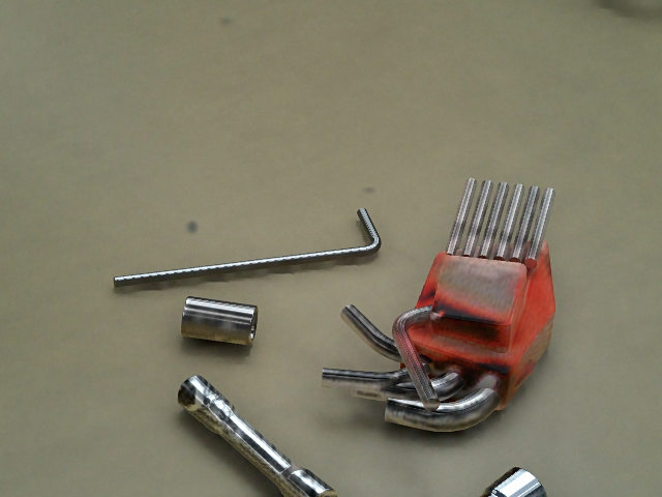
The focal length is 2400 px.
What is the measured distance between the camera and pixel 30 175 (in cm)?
88.1

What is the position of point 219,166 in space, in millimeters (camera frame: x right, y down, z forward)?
(-42, -31, 897)

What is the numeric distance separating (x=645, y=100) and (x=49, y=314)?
27.7 centimetres

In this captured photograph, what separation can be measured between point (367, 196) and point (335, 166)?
0.022 meters

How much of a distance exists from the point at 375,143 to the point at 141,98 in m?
0.093

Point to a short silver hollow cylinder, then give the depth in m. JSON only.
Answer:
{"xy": [236, 317], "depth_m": 0.802}

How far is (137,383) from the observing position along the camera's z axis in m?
0.790

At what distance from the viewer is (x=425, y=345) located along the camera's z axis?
2.569 ft

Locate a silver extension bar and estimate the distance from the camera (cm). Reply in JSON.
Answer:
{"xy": [298, 479], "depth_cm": 74.0}

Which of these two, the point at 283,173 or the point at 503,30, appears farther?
the point at 503,30

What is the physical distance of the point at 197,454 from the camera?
764mm

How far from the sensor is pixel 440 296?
792 millimetres

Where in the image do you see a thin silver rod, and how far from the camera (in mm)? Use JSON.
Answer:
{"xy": [207, 271], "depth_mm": 836}

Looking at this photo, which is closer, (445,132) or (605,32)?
(445,132)

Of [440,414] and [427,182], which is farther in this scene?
[427,182]

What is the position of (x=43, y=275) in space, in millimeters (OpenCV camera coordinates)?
(-100, 10, 833)

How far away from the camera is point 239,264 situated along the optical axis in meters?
0.840

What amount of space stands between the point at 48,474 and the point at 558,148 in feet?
0.893

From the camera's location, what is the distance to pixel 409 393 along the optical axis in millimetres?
778

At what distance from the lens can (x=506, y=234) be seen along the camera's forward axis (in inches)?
32.81
